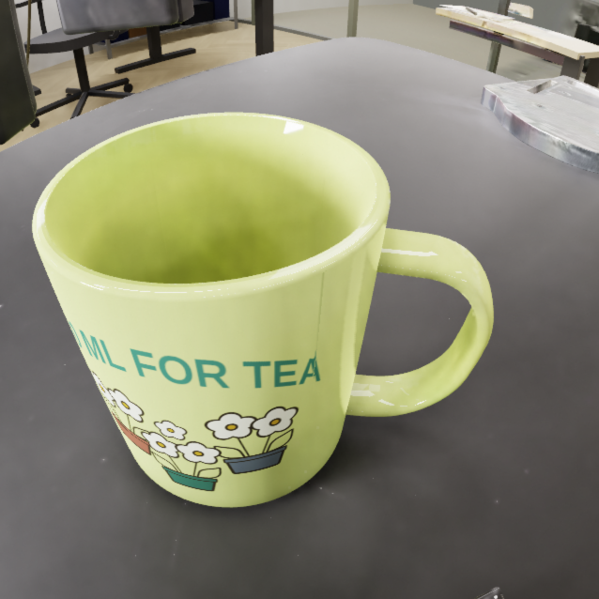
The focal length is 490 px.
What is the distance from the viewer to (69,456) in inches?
6.22

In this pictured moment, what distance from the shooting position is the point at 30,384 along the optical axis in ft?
0.594

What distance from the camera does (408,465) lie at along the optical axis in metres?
0.162

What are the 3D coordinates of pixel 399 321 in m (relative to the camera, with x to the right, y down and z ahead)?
(0.045, 0.009, 0.214)

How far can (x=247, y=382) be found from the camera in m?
0.101

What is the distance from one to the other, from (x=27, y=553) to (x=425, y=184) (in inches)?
11.66

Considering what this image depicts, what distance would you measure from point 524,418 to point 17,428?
0.666 ft

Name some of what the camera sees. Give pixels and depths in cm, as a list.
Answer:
- silver metal plate (534, 115): 38.9 cm
- yellow green mug (238, 403): 10.5 cm

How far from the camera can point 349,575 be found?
5.21 inches

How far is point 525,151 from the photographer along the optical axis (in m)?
0.367

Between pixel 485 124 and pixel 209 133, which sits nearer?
pixel 209 133

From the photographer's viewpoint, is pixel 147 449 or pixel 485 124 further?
pixel 485 124

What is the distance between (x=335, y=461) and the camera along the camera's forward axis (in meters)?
0.163

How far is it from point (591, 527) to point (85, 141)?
0.410 m

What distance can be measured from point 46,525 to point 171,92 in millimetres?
409

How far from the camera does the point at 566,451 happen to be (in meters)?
0.166

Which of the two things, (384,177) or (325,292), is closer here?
(325,292)

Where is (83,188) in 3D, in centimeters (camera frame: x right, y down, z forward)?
(-5.9, -3.2, 12.2)
